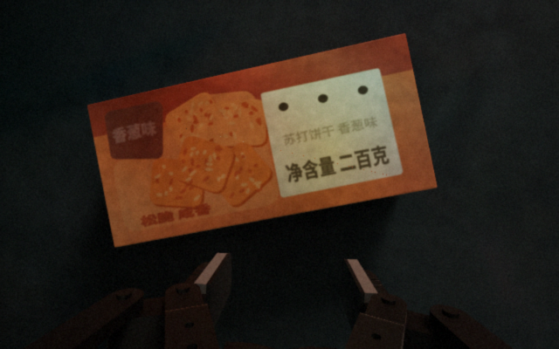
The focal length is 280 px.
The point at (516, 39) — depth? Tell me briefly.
The point at (516, 39) lies at roughly 22.1 centimeters from the camera.
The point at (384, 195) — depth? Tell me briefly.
The point at (384, 195) lies at roughly 16.4 centimeters from the camera.
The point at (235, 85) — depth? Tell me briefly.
The point at (235, 85) lies at roughly 17.3 centimeters from the camera.
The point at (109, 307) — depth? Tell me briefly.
The point at (109, 307) lies at roughly 9.1 centimeters from the camera.
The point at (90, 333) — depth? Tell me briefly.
The point at (90, 333) lies at roughly 7.8 centimeters from the camera.
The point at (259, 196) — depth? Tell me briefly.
The point at (259, 196) lies at roughly 16.8 centimeters from the camera.
